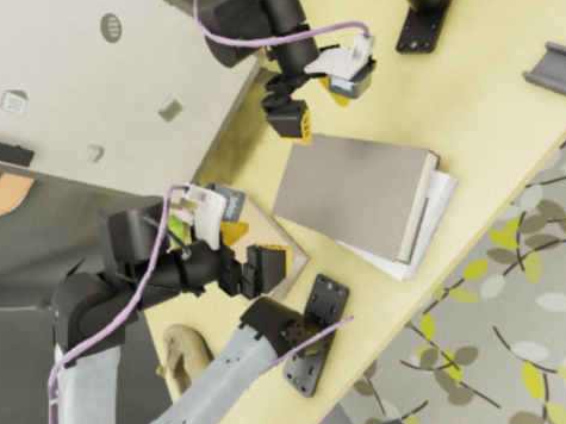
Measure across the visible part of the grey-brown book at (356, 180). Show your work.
True size: about 16.6 cm
Edges: (339, 241), (369, 140)
Apparent size = sqrt((369 - 339)^2 + (241 - 140)^2) = 105 px
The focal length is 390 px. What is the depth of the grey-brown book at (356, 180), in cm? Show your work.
Distance from the camera = focal length * true size / apparent size = 390 * 16.6 / 105 = 61.7 cm
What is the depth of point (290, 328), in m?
0.57
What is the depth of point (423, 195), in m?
0.56
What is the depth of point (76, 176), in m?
0.73
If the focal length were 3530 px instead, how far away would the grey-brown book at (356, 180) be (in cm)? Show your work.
Distance from the camera = focal length * true size / apparent size = 3530 * 16.6 / 105 = 558.1 cm
